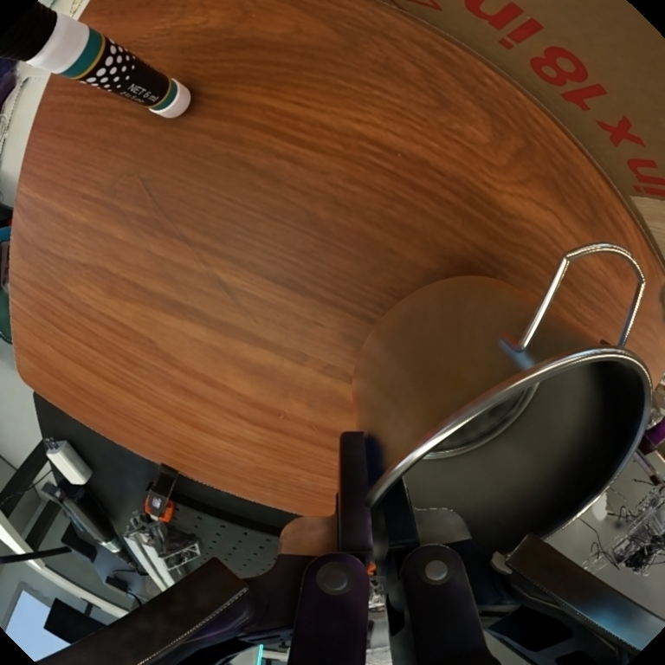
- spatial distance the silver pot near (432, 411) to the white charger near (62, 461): 36 cm
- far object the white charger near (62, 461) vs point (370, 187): the white charger near (62, 461)
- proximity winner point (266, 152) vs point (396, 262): point (266, 152)
